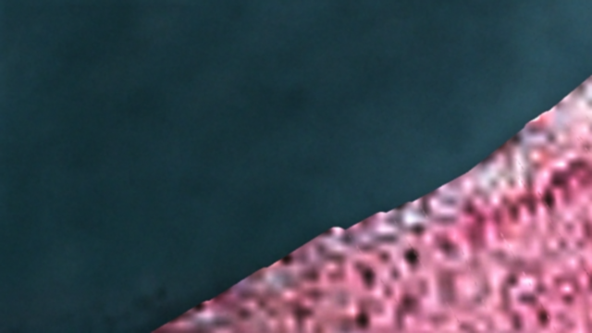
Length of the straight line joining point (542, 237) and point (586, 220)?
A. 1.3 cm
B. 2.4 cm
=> A
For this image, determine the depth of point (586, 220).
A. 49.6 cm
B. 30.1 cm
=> A
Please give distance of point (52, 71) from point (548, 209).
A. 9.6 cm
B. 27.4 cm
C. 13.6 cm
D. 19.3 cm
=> C
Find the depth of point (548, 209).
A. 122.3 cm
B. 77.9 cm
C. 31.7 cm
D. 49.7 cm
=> D
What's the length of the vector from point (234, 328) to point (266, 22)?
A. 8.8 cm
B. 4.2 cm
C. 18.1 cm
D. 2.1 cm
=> A
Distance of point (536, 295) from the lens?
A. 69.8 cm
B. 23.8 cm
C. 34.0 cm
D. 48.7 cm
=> D
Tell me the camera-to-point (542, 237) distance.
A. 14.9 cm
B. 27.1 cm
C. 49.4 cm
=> C
